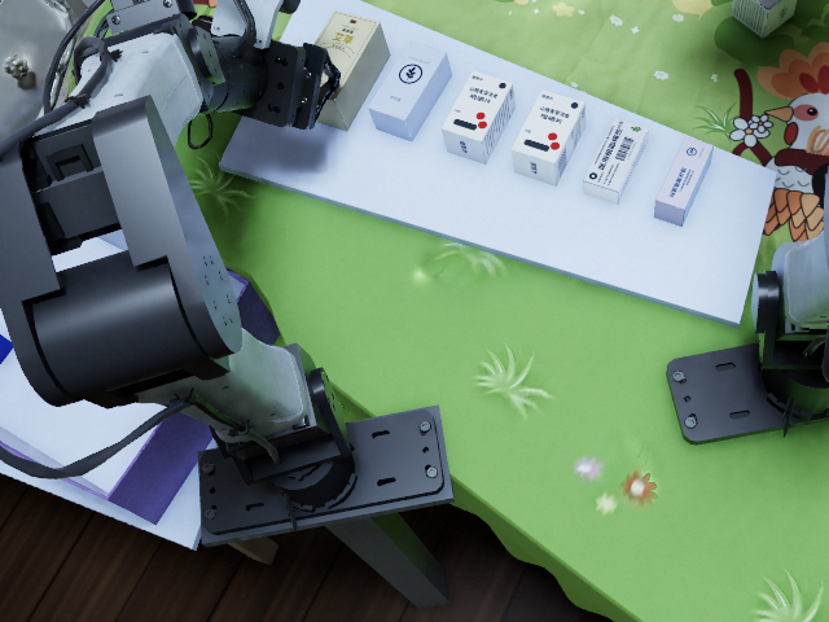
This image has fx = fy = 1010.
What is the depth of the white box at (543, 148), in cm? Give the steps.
Real size ≈ 7.6 cm
Edges: (529, 177), (568, 97)
Size in pixels = √((568 - 529)² + (177 - 97)²) = 89 px
Depth = focal length · real size / size in pixels = 1010 · 7.6 / 89 = 86.2 cm
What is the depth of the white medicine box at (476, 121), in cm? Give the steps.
Real size ≈ 7.7 cm
Edges: (458, 156), (499, 79)
Size in pixels = √((499 - 458)² + (156 - 79)²) = 87 px
Depth = focal length · real size / size in pixels = 1010 · 7.7 / 87 = 89.4 cm
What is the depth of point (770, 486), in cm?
76.2
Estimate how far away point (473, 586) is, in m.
1.328
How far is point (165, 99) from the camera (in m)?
0.577
